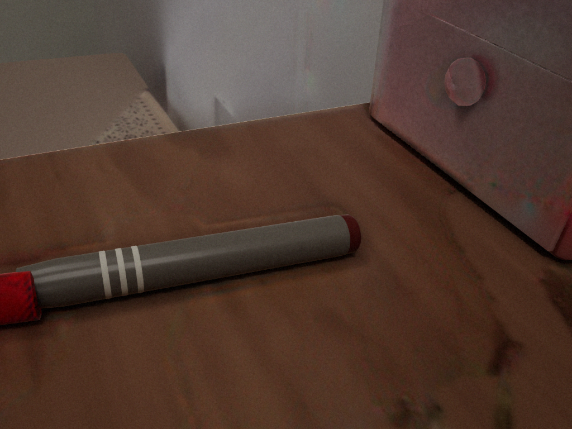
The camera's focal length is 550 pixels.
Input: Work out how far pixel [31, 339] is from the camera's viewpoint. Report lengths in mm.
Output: 130 millimeters
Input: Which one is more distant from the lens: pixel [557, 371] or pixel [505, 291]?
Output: pixel [505, 291]
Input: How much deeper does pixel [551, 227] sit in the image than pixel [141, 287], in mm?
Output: 27 millimeters
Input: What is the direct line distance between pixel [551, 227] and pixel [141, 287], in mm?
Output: 121 millimeters
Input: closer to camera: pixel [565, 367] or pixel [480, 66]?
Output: pixel [565, 367]
